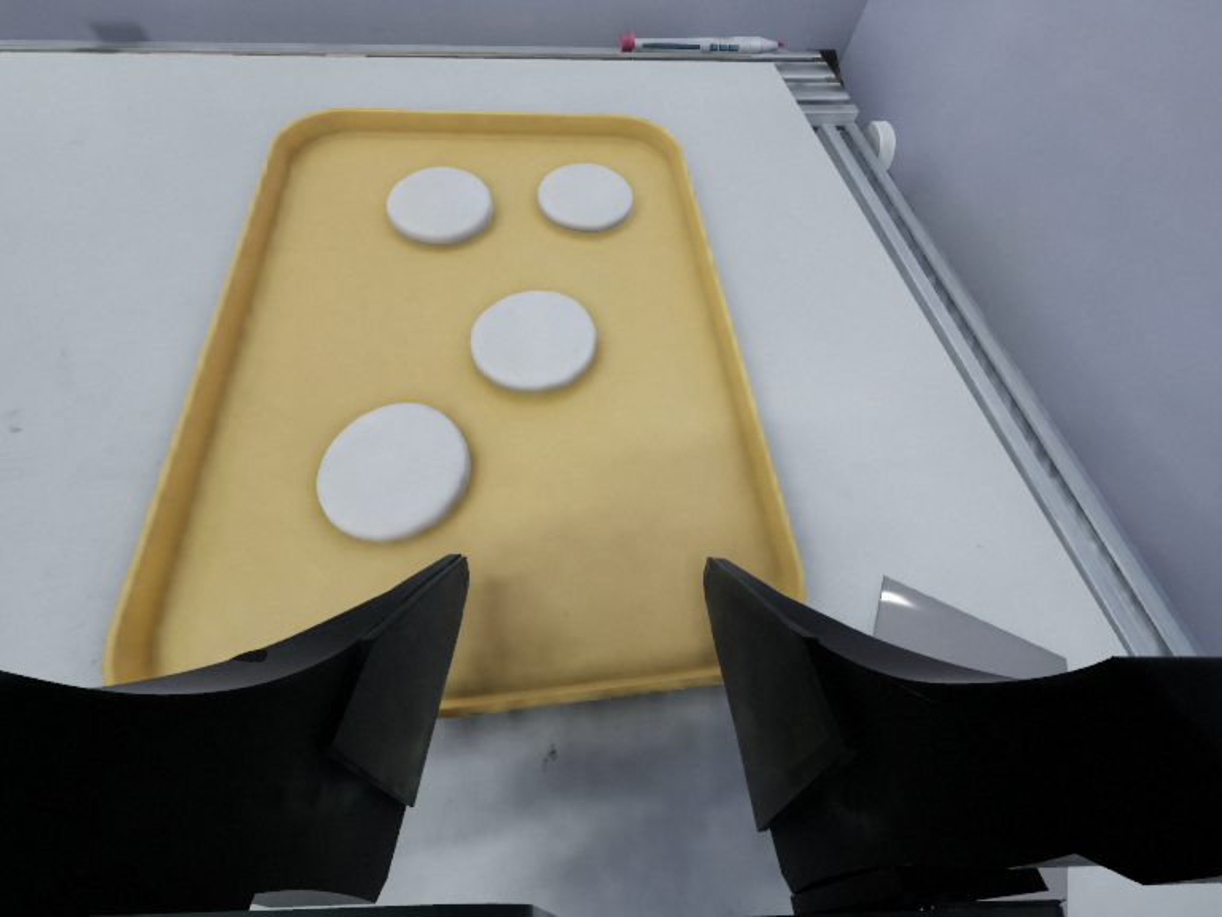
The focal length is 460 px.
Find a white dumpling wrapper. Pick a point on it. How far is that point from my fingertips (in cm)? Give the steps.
Where the fingertips would meet: at (586, 556), depth: about 14.2 cm
White dumpling wrapper: at (381, 481), depth: about 17.1 cm
Ahead = object depth - fingertip depth = 17.1 - 14.2 = 2.9 cm
Right of the fingertips: about -7.8 cm
Down from the fingertips: about -2.1 cm
Total distance = sqrt(ahead^2 + right^2 + down^2) = sqrt(2.9^2 + (-7.8)^2 + (-2.1)^2) = 8.6 cm
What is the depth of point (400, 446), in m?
0.18
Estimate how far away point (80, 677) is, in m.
0.15
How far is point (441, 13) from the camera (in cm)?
33.0
